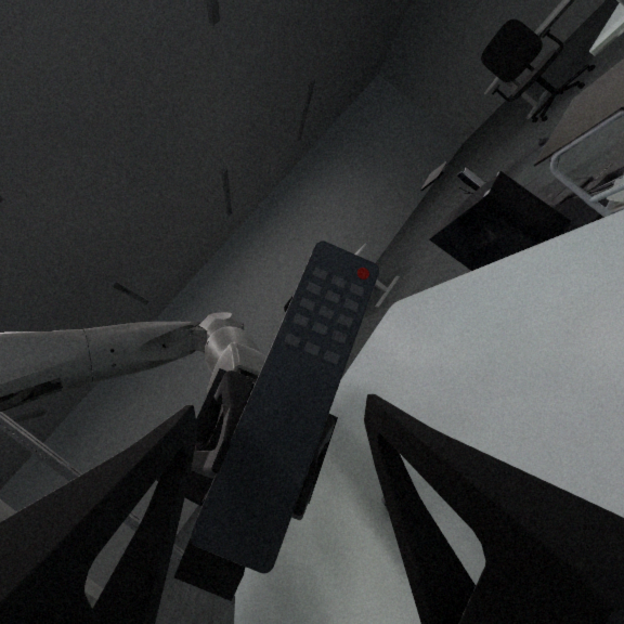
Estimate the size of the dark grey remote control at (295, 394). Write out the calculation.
True span ≈ 15.1 cm
Edge pixels: (228, 559), (354, 253)
Apparent span = √((354 − 228)² + (559 − 253)²) = 331 px
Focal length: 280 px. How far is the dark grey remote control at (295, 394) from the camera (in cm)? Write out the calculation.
Distance from the camera = focal length × true span ÷ apparent span = 280 × 15.1 ÷ 331 = 12.8 cm
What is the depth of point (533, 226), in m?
1.532
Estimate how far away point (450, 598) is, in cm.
7.2
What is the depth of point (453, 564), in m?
0.077
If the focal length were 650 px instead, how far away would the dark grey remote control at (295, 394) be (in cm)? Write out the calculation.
Distance from the camera = focal length × true span ÷ apparent span = 650 × 15.1 ÷ 331 = 29.7 cm
